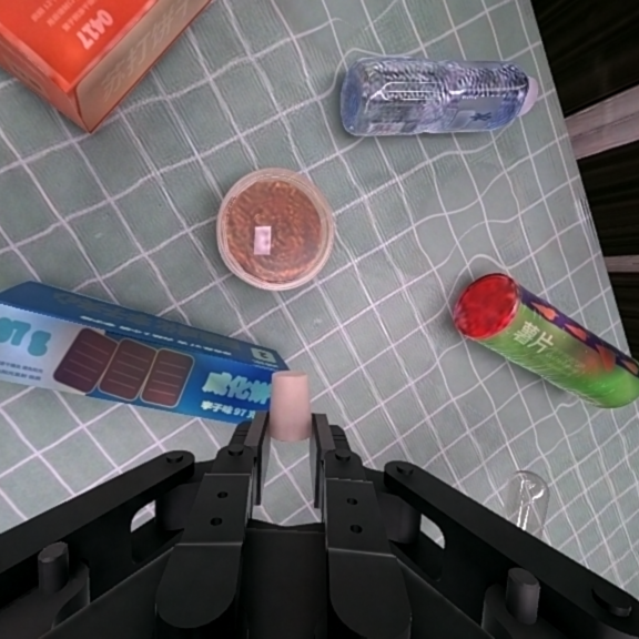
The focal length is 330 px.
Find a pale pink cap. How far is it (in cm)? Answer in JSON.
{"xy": [294, 383], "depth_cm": 13.8}
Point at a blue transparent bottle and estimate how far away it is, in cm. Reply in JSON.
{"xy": [429, 84], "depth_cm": 25.3}
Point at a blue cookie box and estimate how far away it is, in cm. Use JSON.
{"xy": [210, 378], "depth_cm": 24.6}
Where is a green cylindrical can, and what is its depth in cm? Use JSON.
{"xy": [487, 308], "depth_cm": 31.1}
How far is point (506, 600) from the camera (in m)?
0.07
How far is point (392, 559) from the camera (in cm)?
5.8
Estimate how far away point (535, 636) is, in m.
0.06
